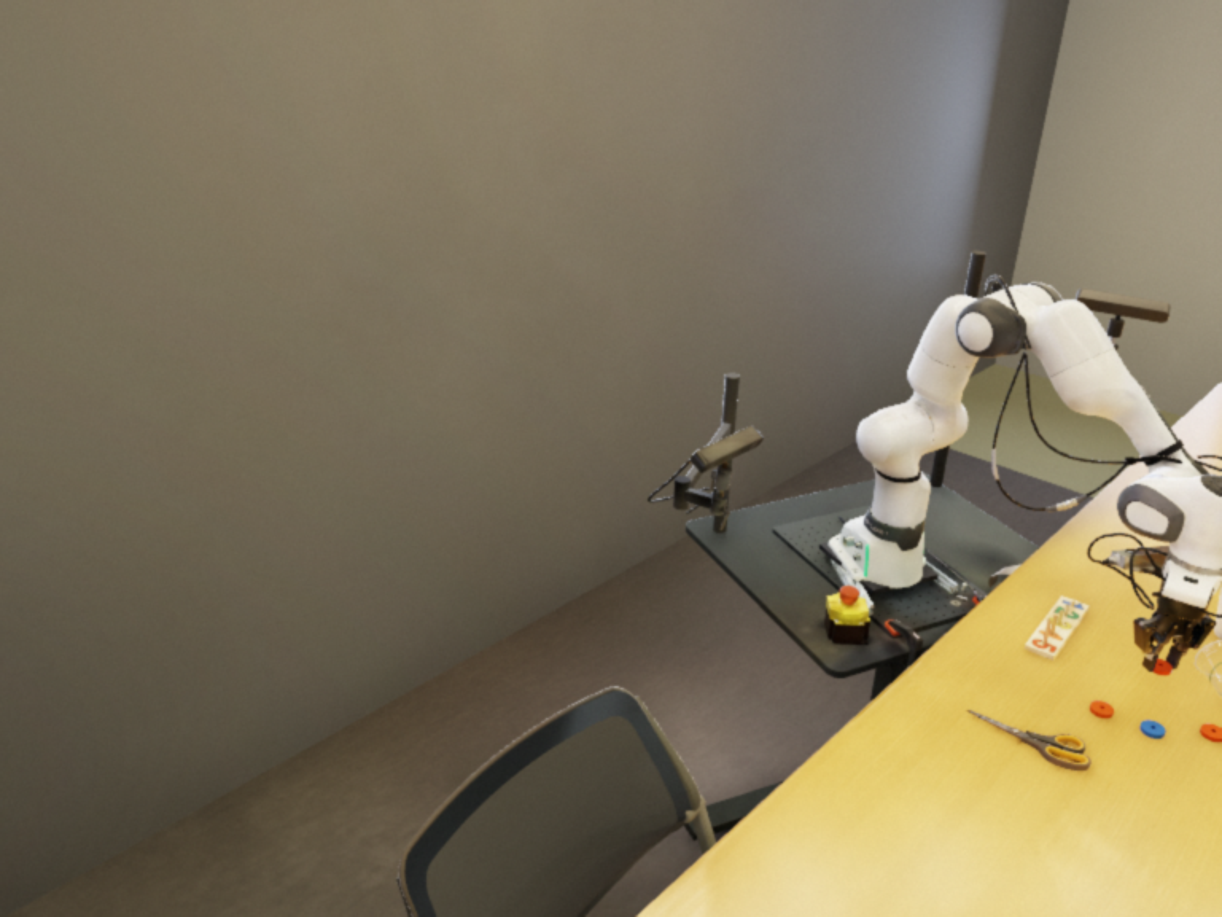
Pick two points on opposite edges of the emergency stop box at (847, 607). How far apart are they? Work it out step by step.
Actual size: about 11.9 cm
Edges: (847, 585), (847, 644)
Apparent size = 644 - 585 = 59 px
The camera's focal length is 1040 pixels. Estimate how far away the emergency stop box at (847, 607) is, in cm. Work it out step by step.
Distance = focal length * actual size / apparent size = 1040 * 11.9 / 59 = 209.8 cm
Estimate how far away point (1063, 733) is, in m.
1.715
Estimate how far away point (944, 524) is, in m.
2.510
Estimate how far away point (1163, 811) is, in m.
1.564
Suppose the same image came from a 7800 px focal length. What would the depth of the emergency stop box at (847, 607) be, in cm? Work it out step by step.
Distance = focal length * actual size / apparent size = 7800 * 11.9 / 59 = 1573.2 cm
